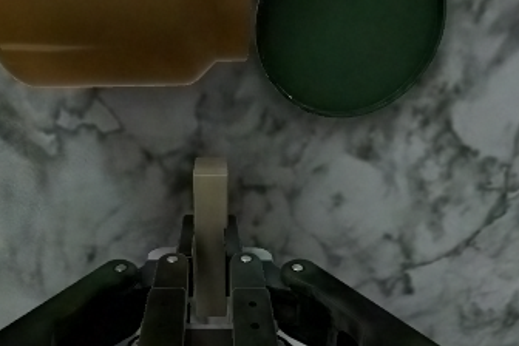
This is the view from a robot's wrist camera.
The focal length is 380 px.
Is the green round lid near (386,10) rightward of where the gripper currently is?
yes
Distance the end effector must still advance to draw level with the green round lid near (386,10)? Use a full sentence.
To be level with the green round lid near (386,10), the gripper must still advance 24 millimetres.
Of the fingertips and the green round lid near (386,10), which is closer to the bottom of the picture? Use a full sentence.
The fingertips are nearer the bottom of the picture than the green round lid near (386,10).
